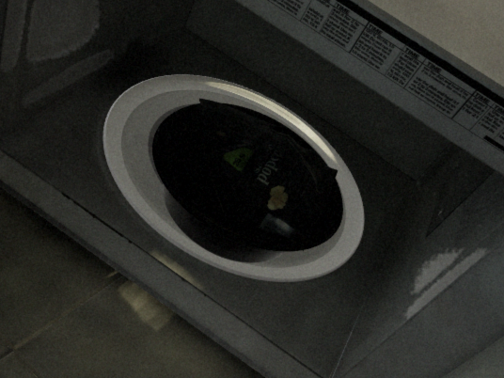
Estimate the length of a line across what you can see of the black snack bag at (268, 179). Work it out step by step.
Physical size: about 14.1 cm
Opposite edges: (171, 137), (326, 204)
Size in the image = sqrt((326 - 171)^2 + (204 - 137)^2) = 169 px
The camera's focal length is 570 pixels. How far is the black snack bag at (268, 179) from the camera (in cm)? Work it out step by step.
Depth = focal length * physical size / size in the image = 570 * 14.1 / 169 = 47.6 cm
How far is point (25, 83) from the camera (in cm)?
48.7
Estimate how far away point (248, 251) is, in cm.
47.1
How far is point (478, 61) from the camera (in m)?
0.285
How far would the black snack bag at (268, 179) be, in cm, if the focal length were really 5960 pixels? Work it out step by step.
Depth = focal length * physical size / size in the image = 5960 * 14.1 / 169 = 497.3 cm
